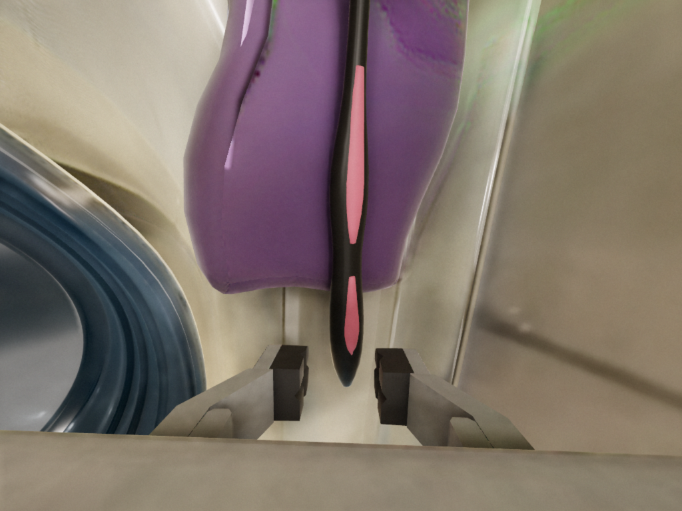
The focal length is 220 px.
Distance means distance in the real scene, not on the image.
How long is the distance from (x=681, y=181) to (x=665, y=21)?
0.049 metres

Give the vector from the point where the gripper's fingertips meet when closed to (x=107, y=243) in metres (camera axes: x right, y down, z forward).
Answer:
(-0.106, -0.047, 0.014)

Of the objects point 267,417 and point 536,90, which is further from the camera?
point 536,90

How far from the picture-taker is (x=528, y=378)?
10.2 centimetres

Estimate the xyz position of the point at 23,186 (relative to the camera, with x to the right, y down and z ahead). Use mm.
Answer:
(-127, -28, 90)

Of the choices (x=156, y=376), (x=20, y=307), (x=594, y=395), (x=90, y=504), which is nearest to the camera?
(x=90, y=504)

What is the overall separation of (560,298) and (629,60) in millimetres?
84

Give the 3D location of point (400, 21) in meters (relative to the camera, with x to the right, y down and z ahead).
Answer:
(0.018, -0.071, 0.069)

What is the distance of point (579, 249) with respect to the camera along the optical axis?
0.284 feet

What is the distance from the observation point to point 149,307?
5.39 inches

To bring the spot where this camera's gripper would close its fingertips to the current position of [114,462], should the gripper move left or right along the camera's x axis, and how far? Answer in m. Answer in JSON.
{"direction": "left", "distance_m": 0.033}

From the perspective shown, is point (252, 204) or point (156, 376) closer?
point (252, 204)

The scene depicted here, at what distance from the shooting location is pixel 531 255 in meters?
0.098

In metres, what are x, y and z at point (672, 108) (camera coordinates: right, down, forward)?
(0.102, -0.045, 0.069)

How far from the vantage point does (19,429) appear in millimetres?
184

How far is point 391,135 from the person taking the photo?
0.249 feet

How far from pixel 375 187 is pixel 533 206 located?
0.072 meters

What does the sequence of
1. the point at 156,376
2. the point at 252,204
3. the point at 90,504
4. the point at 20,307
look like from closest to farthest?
the point at 90,504 < the point at 252,204 < the point at 156,376 < the point at 20,307

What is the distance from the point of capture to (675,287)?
0.234ft

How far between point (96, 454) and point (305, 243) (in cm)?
5.8

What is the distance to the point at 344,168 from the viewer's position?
0.063 m

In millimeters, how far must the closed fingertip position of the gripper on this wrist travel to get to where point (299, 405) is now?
23

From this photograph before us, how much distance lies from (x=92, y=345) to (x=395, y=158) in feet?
0.981

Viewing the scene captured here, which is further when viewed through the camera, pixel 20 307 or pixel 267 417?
pixel 20 307

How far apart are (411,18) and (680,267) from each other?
11.5 cm

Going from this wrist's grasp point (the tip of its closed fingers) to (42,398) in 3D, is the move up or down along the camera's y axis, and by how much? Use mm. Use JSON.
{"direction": "down", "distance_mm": 79}

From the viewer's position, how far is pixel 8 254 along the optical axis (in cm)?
16.7
